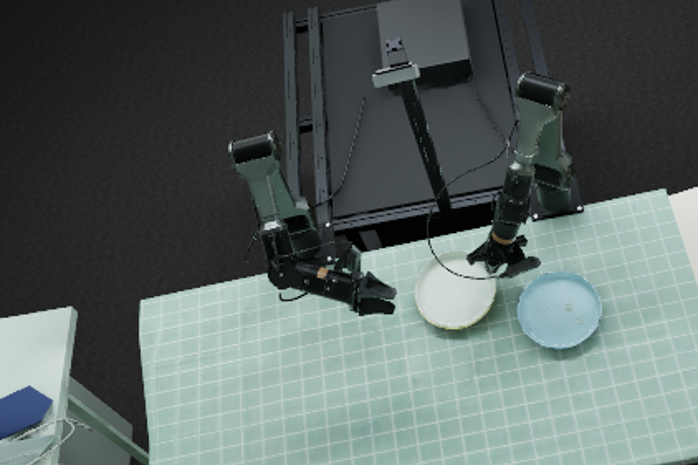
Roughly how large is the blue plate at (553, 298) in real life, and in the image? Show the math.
Actual size ≈ 18.0 cm
Opposite edges: (531, 338), (587, 281)
Size in the image = √((587 − 531)² + (338 − 281)²) = 80 px
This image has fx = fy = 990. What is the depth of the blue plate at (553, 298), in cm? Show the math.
Depth = focal length × actual size / size in the image = 990 × 18.0 / 80 = 222.8 cm
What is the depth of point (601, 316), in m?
2.155
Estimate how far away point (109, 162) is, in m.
3.584
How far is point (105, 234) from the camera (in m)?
3.408
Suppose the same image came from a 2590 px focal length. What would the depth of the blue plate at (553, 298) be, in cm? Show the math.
Depth = focal length × actual size / size in the image = 2590 × 18.0 / 80 = 582.8 cm
